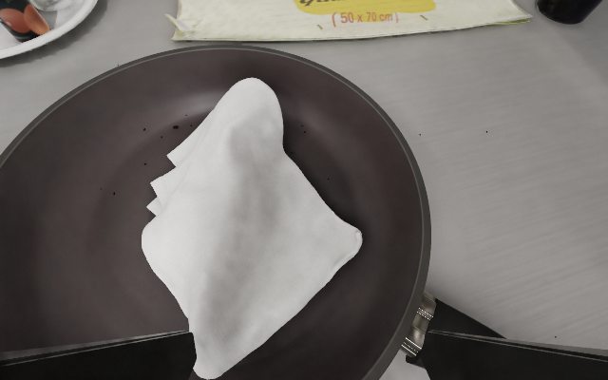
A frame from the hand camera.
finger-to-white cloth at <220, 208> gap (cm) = 11.6
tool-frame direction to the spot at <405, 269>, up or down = down
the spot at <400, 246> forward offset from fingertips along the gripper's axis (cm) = 11.5
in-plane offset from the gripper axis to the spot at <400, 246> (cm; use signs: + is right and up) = [7.2, -3.1]
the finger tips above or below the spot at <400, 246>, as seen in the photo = below
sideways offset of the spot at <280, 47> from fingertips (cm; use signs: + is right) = -3.2
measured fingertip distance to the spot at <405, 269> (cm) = 12.2
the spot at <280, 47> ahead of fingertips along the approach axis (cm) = 32.9
